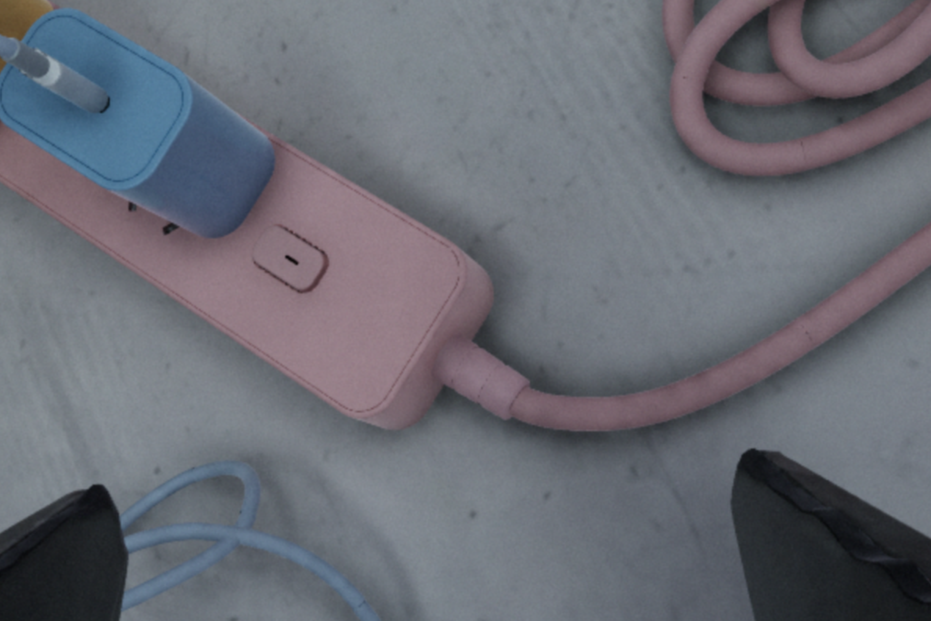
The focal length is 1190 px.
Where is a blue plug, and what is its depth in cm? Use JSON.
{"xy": [176, 156], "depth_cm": 23.6}
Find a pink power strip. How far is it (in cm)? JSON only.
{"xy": [384, 287], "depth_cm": 26.1}
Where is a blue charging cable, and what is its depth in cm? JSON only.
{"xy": [254, 537], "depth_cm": 24.8}
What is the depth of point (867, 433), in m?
0.259
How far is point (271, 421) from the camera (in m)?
0.290
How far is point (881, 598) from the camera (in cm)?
9.8
